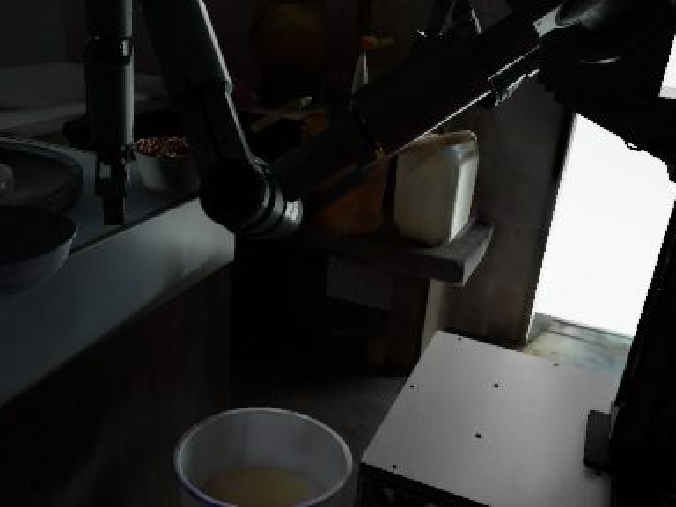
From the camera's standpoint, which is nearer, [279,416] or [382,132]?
[382,132]

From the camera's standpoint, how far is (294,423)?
1303 millimetres

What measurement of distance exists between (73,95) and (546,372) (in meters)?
1.630

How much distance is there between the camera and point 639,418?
110.2 cm

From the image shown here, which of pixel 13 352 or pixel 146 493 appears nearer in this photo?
pixel 13 352

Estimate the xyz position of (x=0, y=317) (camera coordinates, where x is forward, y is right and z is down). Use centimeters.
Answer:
(86.3, -44.7, 8.5)

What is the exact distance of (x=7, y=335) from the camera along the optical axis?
0.880 metres

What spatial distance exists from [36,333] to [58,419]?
17.4 cm

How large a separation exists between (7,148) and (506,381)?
116.3 cm

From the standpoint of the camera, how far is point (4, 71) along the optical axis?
2351 millimetres

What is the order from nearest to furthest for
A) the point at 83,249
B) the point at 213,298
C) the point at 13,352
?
1. the point at 13,352
2. the point at 83,249
3. the point at 213,298

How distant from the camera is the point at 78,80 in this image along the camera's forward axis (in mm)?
2310

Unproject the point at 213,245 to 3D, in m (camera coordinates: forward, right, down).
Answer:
(1.324, -0.255, -0.016)

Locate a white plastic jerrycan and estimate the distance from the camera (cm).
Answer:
[435, 203], 186.3 cm

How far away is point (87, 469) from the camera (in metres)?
1.111

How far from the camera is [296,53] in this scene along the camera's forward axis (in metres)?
2.039

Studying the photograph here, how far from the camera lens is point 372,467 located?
1123 millimetres

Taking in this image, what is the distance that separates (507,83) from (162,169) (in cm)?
90.2
